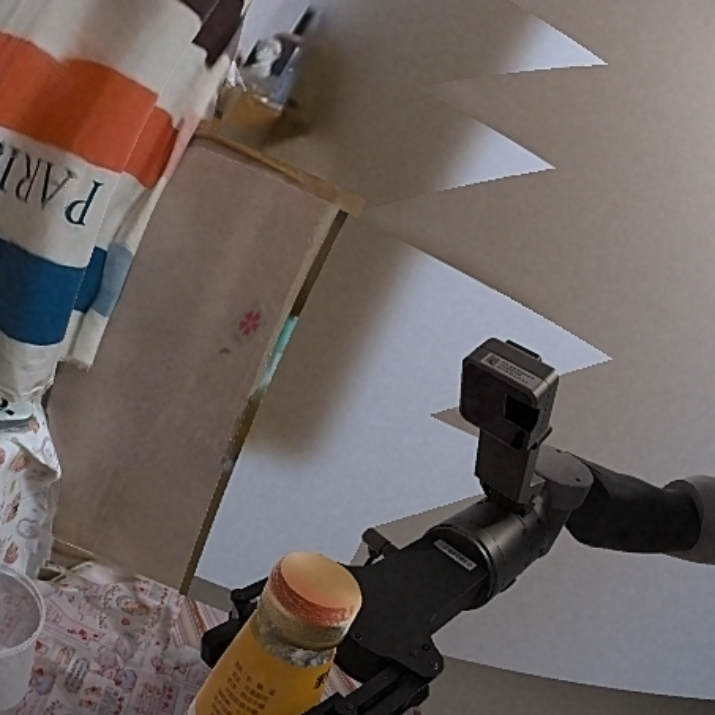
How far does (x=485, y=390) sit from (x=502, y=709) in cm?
143.3

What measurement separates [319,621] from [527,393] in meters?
0.127

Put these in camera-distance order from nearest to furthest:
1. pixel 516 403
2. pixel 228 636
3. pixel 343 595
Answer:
1. pixel 343 595
2. pixel 228 636
3. pixel 516 403

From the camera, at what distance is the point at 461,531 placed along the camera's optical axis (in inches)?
10.93

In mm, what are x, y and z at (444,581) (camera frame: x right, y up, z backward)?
(44, -116, -249)

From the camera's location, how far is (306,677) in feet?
0.528

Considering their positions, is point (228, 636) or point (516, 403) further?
point (516, 403)

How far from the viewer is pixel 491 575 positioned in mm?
264

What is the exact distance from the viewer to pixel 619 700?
141.7 cm

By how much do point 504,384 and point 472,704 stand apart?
1.381 m

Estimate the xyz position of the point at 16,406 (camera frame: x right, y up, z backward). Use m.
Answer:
(-0.353, -0.041, -0.457)

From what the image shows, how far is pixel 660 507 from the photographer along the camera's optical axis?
1.194 ft

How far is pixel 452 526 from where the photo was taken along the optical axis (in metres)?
0.283

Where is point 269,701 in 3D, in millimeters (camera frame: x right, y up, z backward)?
(-35, -124, -159)

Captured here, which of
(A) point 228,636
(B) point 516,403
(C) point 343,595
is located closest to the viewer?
(C) point 343,595

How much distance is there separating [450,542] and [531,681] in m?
1.540

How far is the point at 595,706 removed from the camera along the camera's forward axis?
4.411 ft

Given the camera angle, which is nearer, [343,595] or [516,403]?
[343,595]

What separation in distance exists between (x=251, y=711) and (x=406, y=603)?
0.312 feet

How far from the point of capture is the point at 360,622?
0.691 ft

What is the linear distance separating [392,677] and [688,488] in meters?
0.359

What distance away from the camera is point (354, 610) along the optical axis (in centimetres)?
16.2
